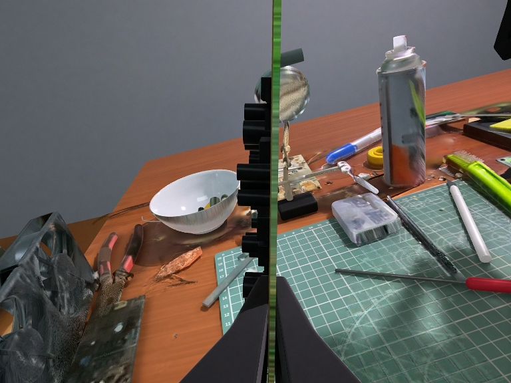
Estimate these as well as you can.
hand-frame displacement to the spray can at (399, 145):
14.0 cm right, 4.2 cm down, 26.9 cm forward
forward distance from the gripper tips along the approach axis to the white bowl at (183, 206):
29.2 cm
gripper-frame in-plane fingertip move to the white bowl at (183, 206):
11.7 cm left, 14.1 cm down
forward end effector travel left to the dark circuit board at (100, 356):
8.0 cm
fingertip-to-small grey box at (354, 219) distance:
23.5 cm
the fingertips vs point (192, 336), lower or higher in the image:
higher
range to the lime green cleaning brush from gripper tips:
32.0 cm
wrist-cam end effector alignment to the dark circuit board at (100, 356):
13.2 cm left, 15.4 cm down
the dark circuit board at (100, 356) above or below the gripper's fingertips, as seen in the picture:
below
